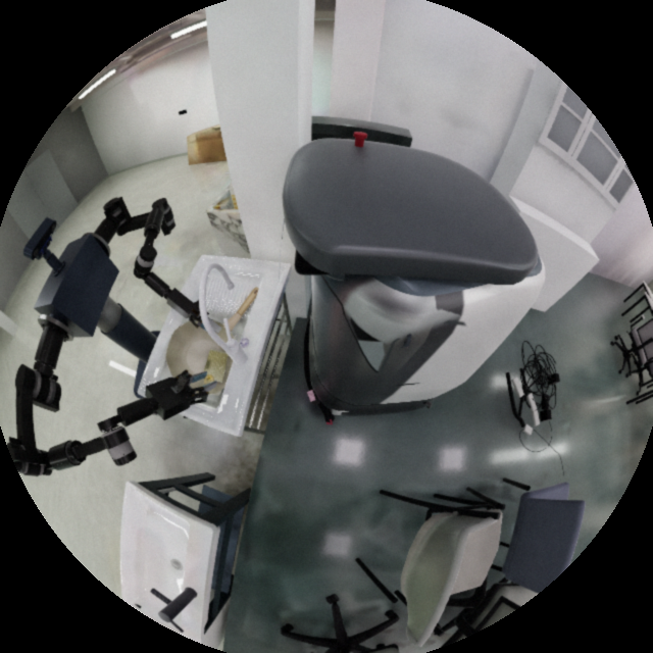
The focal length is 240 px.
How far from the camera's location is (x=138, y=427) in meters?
1.244

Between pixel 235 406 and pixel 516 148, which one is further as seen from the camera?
pixel 516 148

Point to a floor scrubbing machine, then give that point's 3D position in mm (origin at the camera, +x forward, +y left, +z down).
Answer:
[383, 246], at (300, -77, -109)

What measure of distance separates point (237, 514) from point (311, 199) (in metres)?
1.381

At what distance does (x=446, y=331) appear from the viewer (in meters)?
0.388

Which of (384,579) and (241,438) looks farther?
(241,438)

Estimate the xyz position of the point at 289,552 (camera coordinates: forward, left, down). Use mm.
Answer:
(784, 188, 1139)

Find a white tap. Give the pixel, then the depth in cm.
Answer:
[236,355], 70.0 cm

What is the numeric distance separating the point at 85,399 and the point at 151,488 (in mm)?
1663

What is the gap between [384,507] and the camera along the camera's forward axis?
0.923 metres

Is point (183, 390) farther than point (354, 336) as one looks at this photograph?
Yes

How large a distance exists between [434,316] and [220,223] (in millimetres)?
1334

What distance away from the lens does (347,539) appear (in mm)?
836

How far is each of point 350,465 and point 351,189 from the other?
3.794ft

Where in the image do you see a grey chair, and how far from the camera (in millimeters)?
[443,547], 396 millimeters

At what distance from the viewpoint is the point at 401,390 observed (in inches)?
27.93

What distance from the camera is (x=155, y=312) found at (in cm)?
170.5

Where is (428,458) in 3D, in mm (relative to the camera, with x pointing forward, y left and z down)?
(1046, -546, 711)

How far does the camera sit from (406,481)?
0.991 metres

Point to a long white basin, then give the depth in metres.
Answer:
[169,542], 0.507 metres

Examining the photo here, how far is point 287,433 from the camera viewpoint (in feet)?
3.617
